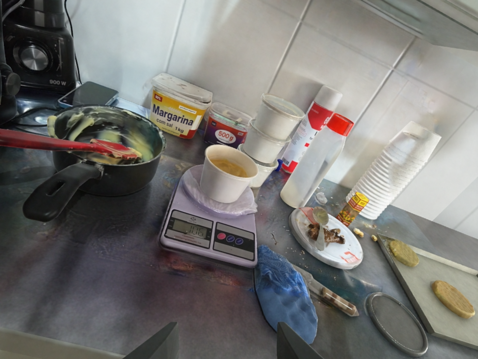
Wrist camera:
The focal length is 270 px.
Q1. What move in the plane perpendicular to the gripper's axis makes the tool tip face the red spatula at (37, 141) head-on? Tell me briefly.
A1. Move 22.5 cm to the left and 6.8 cm up.

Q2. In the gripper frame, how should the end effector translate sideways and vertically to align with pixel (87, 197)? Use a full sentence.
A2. It's 22.9 cm to the left and 1.9 cm down in the gripper's frame.

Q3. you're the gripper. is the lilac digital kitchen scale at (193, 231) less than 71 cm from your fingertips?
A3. Yep

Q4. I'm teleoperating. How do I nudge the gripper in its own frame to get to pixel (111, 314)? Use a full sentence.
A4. Go 13.6 cm to the left, 11.7 cm down and 17.4 cm forward.

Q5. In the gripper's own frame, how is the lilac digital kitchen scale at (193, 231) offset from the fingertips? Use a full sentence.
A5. It's 6.6 cm to the left, 7.3 cm down and 31.1 cm forward.

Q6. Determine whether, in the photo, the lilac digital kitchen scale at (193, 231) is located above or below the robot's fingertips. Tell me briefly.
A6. In the photo, the lilac digital kitchen scale at (193, 231) is above the robot's fingertips.

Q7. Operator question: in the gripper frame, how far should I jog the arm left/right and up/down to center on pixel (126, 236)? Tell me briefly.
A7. You'd move 15.7 cm to the left and 6.8 cm down.

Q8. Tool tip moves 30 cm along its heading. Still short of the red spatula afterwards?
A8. Nope

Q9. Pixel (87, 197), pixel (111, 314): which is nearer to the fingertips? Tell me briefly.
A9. pixel (111, 314)

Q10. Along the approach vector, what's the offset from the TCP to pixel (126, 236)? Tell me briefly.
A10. Close to 27.4 cm.

